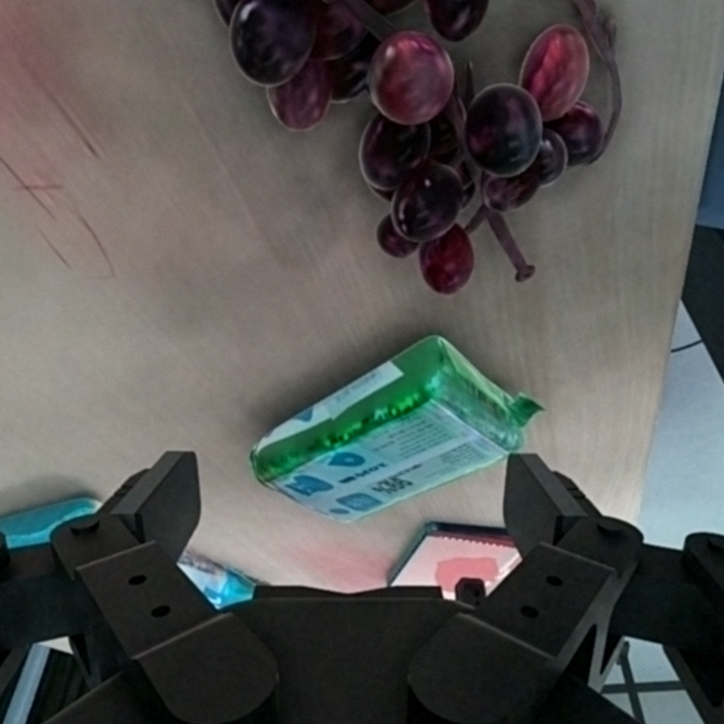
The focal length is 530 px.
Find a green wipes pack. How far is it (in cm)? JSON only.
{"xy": [430, 402], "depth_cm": 21.1}
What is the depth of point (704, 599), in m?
0.10
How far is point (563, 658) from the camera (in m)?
0.07
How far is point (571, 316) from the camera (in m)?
0.22
